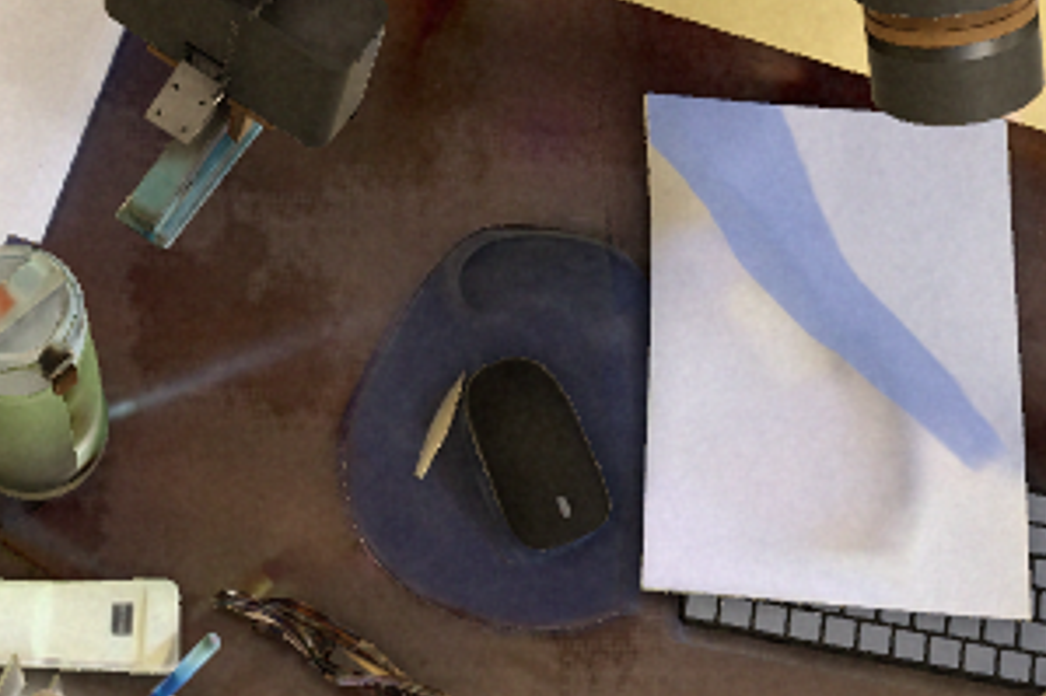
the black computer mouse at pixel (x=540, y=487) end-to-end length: 0.4 ft.
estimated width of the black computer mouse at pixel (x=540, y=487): 0.2 ft.
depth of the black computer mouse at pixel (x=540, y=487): 5.2 ft.
